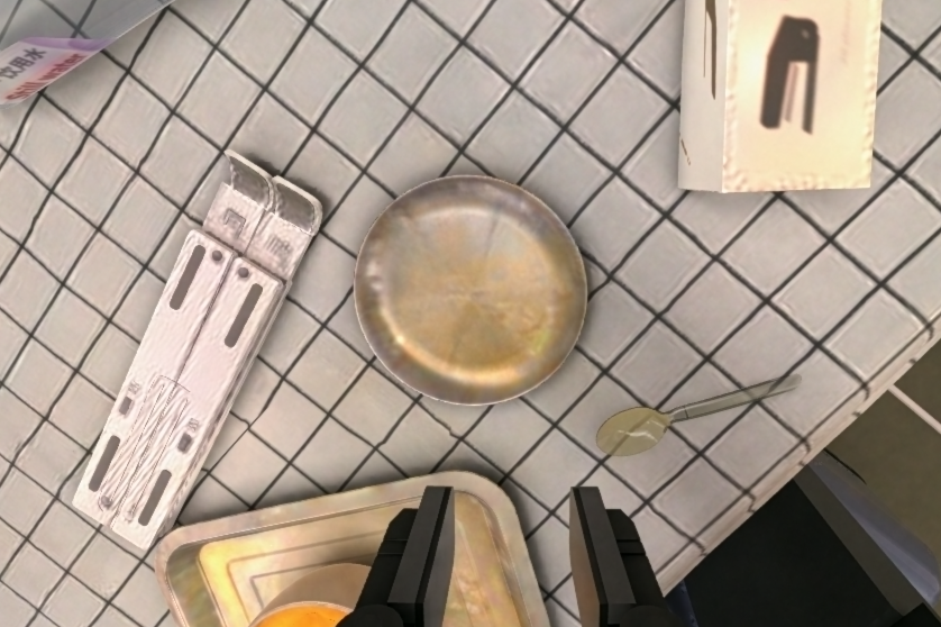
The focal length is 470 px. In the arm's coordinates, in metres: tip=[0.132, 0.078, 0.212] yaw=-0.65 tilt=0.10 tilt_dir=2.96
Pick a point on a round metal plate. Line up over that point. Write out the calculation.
Round metal plate: at (494, 265)
Where the gripper would land: (538, 321)
Gap right in the picture: about -0.027 m
Gap up in the picture: about 0.034 m
Picture right, in the arm's axes = (cos(yaw), sin(yaw)) = (cos(-0.65), sin(-0.65)) = (0.796, -0.605)
Picture up, in the arm's axes = (-sin(yaw), cos(yaw)) = (0.605, 0.796)
Move = gap right * picture right + gap up * picture up = -0.027 * (0.796, -0.605) + 0.034 * (0.605, 0.796) = (-0.001, 0.043) m
Target = tip + move = (0.132, 0.078) + (-0.001, 0.043) = (0.131, 0.121) m
Length of the move = sqrt((-0.001)^2 + 0.043^2) = 0.043 m
Lined up before moving (within 0.02 m)? 0.043 >= 0.02, so no
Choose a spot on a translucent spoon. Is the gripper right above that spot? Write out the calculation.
Translucent spoon: at (633, 428)
Where the gripper would land: (538, 321)
Gap right in the picture: about 0.060 m
Gap up in the picture: about -0.067 m
Picture right, in the arm's axes = (cos(yaw), sin(yaw)) = (cos(-0.65), sin(-0.65)) = (0.796, -0.605)
Picture up, in the arm's axes = (-sin(yaw), cos(yaw)) = (0.605, 0.796)
Move = gap right * picture right + gap up * picture up = 0.060 * (0.796, -0.605) + (-0.067) * (0.605, 0.796) = (0.007, -0.090) m
Target = tip + move = (0.132, 0.078) + (0.007, -0.090) = (0.139, -0.012) m
Length of the move = sqrt(0.007^2 + (-0.090)^2) = 0.090 m
Lined up (within 0.02 m)? 0.090 >= 0.02, so no
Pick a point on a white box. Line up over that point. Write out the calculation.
White box: at (807, 102)
Where the gripper would land: (538, 321)
Gap right in the picture: about 0.116 m
Gap up in the picture: about 0.118 m
Picture right, in the arm's axes = (cos(yaw), sin(yaw)) = (cos(-0.65), sin(-0.65)) = (0.796, -0.605)
Picture up, in the arm's axes = (-sin(yaw), cos(yaw)) = (0.605, 0.796)
Move = gap right * picture right + gap up * picture up = 0.116 * (0.796, -0.605) + 0.118 * (0.605, 0.796) = (0.164, 0.024) m
Target = tip + move = (0.132, 0.078) + (0.164, 0.024) = (0.296, 0.102) m
Length of the move = sqrt(0.164^2 + 0.024^2) = 0.166 m
Lined up before moving (within 0.02 m)? 0.166 >= 0.02, so no
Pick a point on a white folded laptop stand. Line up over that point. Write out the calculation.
White folded laptop stand: at (182, 335)
Where the gripper would land: (538, 321)
Gap right in the picture: about -0.222 m
Gap up in the picture: about -0.012 m
Picture right, in the arm's axes = (cos(yaw), sin(yaw)) = (cos(-0.65), sin(-0.65)) = (0.796, -0.605)
Picture up, in the arm's axes = (-sin(yaw), cos(yaw)) = (0.605, 0.796)
Move = gap right * picture right + gap up * picture up = -0.222 * (0.796, -0.605) + (-0.012) * (0.605, 0.796) = (-0.184, 0.125) m
Target = tip + move = (0.132, 0.078) + (-0.184, 0.125) = (-0.052, 0.203) m
Length of the move = sqrt((-0.184)^2 + 0.125^2) = 0.222 m
Lined up before moving (within 0.02 m)? 0.222 >= 0.02, so no
